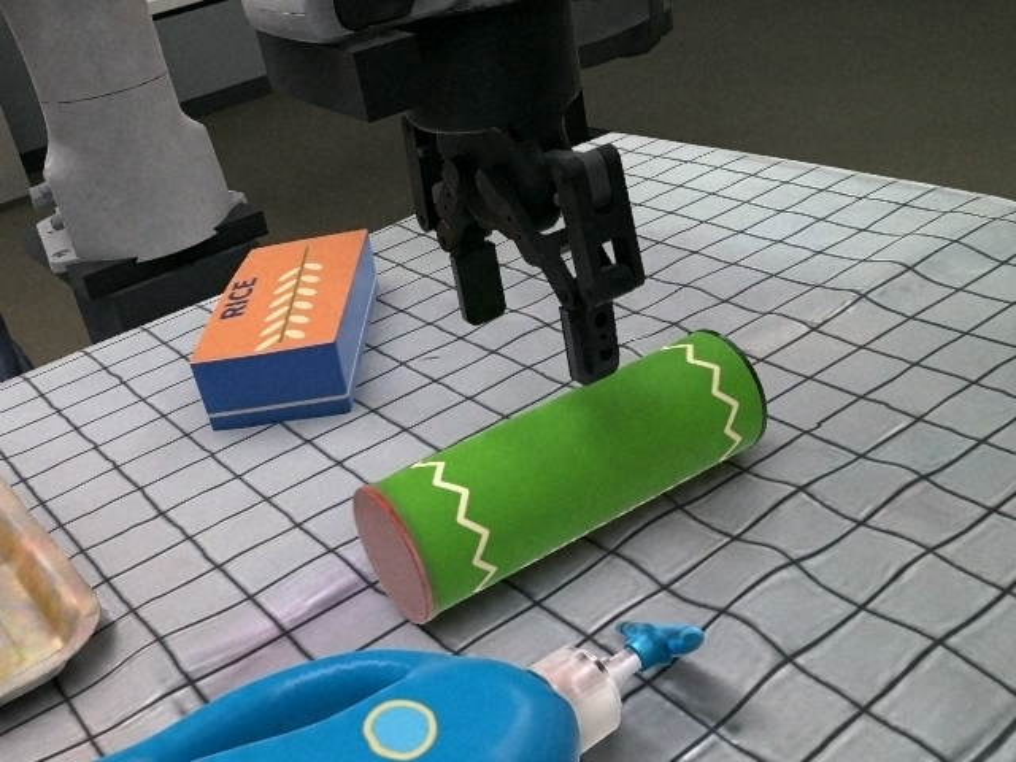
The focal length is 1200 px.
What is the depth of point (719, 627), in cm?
50.5
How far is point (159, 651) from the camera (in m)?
0.559
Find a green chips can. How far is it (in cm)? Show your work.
Position in the image: (489, 532)
Endpoints: (552, 399), (611, 520)
Apparent span = √((611 - 552)² + (520 - 399)²) = 135 px
Physical span ≈ 6.5 cm
Distance from the camera = focal length × physical span / apparent span = 1200 × 6.5 / 135 = 57.8 cm
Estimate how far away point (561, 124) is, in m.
0.478
